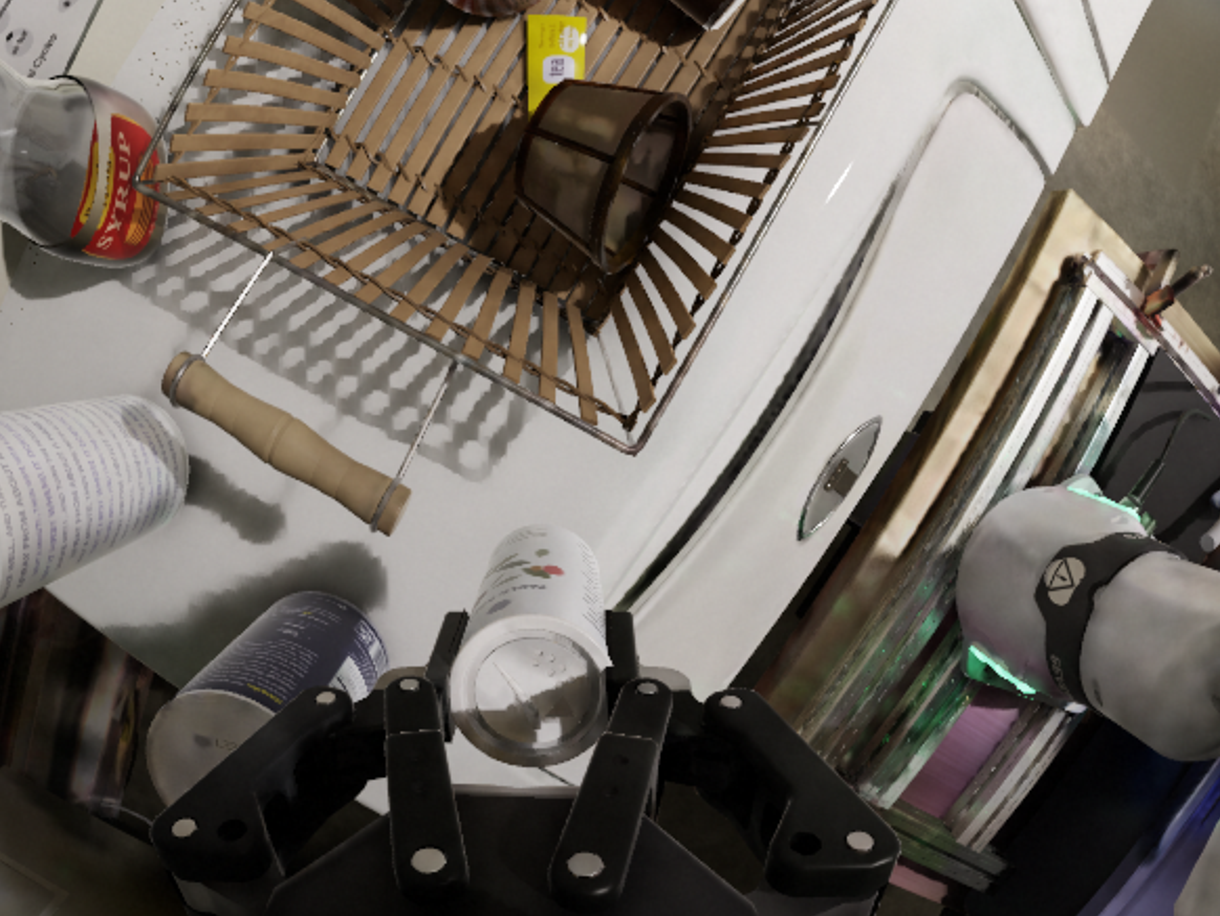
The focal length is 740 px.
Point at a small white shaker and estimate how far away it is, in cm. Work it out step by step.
Pixel: (520, 696)
Edges: (461, 645), (605, 645)
Apparent size = 605 − 461 = 144 px
True size ≈ 3.4 cm
Depth = focal length × true size / apparent size = 740 × 3.4 / 144 = 17.5 cm
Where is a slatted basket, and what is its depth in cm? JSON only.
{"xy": [265, 437], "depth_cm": 25.4}
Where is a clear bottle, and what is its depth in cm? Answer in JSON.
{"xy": [26, 145], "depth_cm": 22.6}
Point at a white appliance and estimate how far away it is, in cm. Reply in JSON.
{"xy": [954, 166], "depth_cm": 39.2}
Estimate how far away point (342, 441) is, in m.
0.389
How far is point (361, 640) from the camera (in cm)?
38.2
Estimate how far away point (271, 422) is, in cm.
25.5
